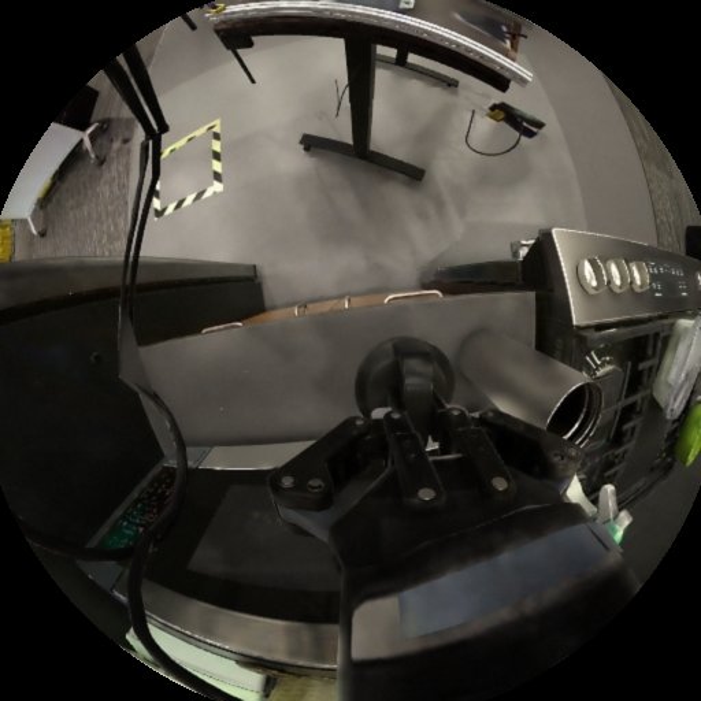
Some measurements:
How far is the stove grate located at (586, 338) to the stove knob located at (586, 270)? (Unit: m) Use a full sentence. Answer: The distance separating the stove grate located at (586, 338) and the stove knob located at (586, 270) is roughly 0.089 m.
What's the z-distance of the stove grate located at (586, 338) from the camera? (Unit: m) Use a full sentence. Answer: Relative to the camera, the stove grate located at (586, 338) sits at a depth of 0.225 m.
I want to know how far the surface at (182, 114) is from the surface at (315, 531). (Unit: m) Use a full sentence. Answer: A straight line from the surface at (182, 114) to the surface at (315, 531) would be 1.983 m long.
Quick one: depth of the stove knob located at (586, 270)? (Unit: m) Use a full sentence. Answer: From where the picture was taken, the stove knob located at (586, 270) is about 0.222 m away.
